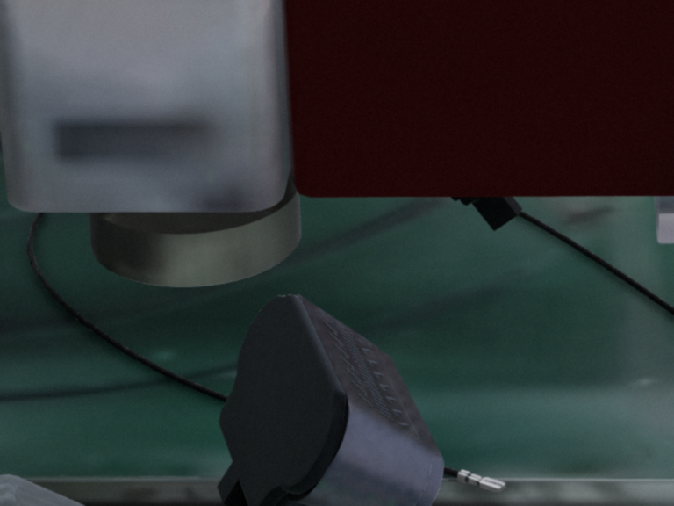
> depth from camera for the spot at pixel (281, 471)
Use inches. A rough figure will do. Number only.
30
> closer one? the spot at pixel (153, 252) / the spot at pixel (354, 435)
spot at pixel (354, 435)
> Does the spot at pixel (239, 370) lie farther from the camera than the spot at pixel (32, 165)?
no
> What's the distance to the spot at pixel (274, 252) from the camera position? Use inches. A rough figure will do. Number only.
42
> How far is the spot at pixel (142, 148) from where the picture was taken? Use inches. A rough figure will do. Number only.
41
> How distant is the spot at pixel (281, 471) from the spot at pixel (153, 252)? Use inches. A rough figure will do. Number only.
13
